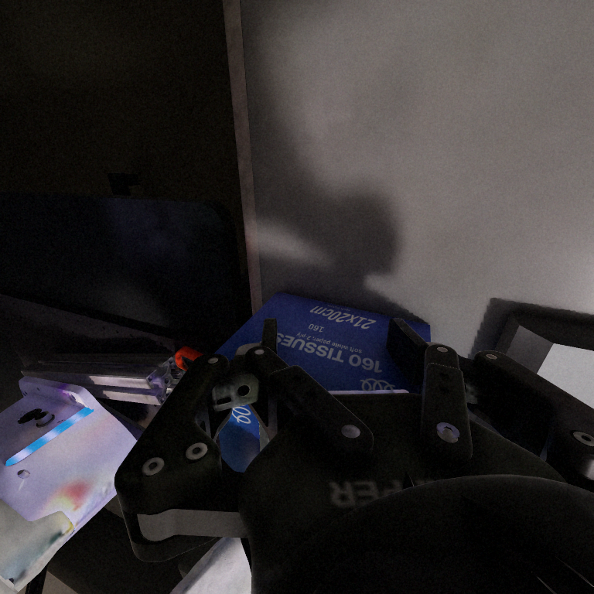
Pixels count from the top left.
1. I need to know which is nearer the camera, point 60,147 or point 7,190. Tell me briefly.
Point 7,190 is nearer the lens.
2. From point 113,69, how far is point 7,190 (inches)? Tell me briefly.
Roughly 38.3 in.
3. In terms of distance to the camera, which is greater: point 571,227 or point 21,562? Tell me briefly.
That would be point 21,562.
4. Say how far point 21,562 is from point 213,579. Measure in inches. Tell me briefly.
I'd say 11.4 in.
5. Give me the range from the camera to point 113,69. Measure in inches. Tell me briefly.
That's 39.9 in.
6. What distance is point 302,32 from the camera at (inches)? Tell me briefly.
6.0 in or so.
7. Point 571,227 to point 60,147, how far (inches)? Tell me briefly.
Roughly 69.2 in in a straight line.
